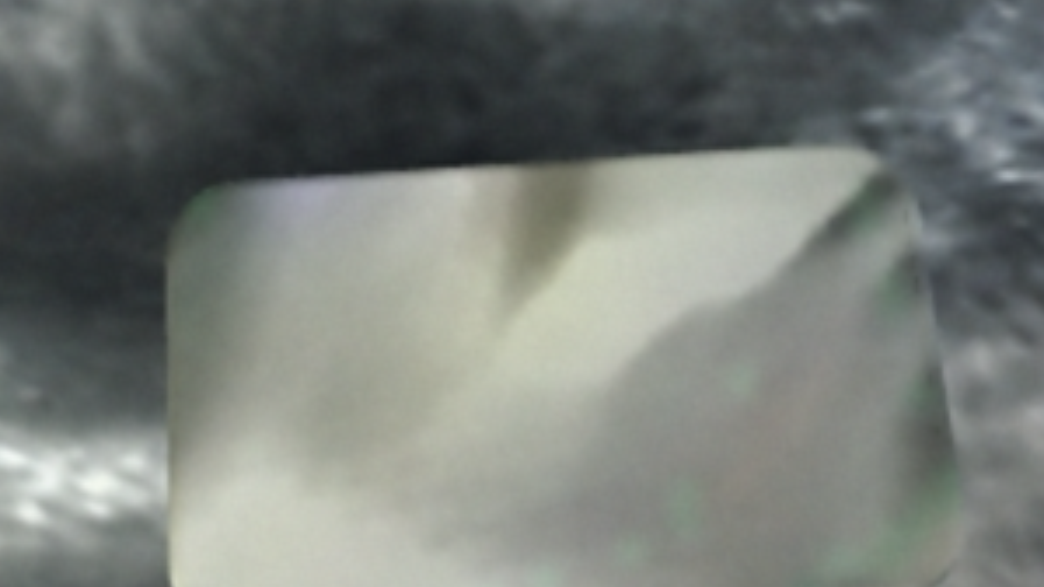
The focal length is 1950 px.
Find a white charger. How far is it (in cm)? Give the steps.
Location: (375, 431)
Edges: (167, 485), (952, 435)
Span in the image = sqrt((952 - 167)^2 + (485 - 435)^2) = 787 px
Physical span ≈ 3.7 cm
Depth = focal length * physical span / span in the image = 1950 * 3.7 / 787 = 9.2 cm
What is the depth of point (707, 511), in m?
0.091
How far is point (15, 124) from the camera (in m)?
0.113
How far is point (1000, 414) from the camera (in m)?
0.138
